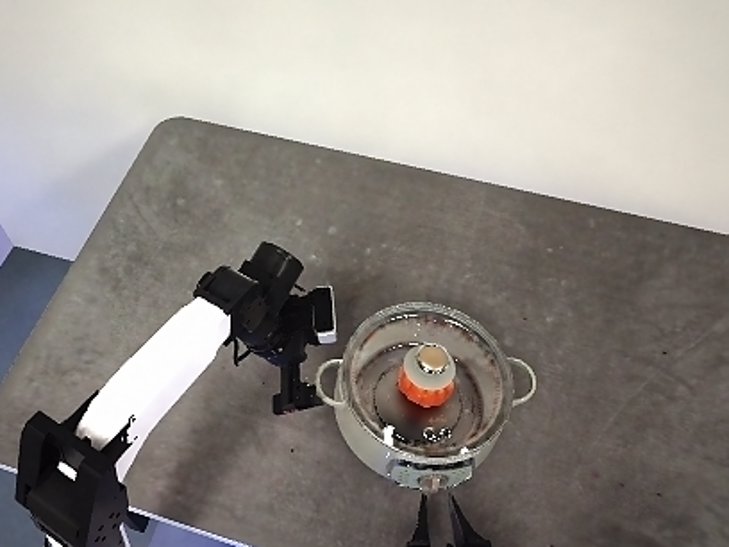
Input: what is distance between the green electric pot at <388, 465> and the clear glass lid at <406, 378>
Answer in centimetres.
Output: roughly 12.4 cm
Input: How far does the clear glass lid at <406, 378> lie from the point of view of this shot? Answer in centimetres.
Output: roughly 89.7 cm
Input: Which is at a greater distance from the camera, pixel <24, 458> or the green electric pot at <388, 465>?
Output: the green electric pot at <388, 465>
